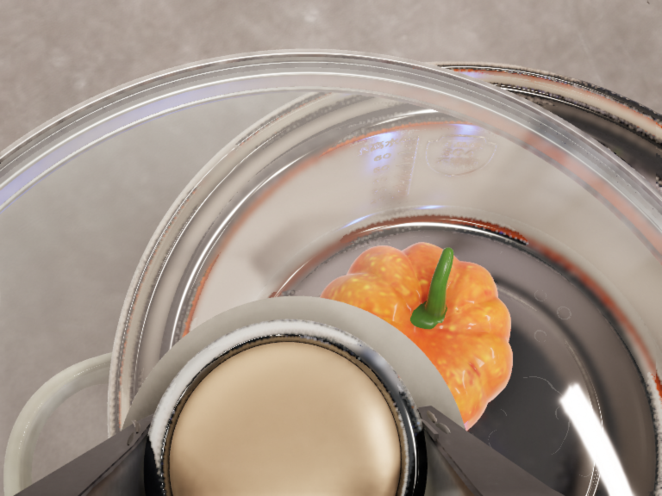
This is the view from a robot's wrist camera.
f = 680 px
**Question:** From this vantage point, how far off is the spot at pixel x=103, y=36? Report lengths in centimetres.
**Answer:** around 44.1cm

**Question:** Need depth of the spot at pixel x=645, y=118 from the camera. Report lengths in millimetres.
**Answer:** around 253mm

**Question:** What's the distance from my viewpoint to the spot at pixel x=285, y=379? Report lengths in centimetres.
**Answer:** around 11.0cm

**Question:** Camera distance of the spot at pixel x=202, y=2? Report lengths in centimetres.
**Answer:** around 45.3cm

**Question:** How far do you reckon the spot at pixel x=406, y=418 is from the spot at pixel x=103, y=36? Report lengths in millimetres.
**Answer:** around 402mm

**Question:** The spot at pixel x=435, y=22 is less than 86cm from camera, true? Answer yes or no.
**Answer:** yes

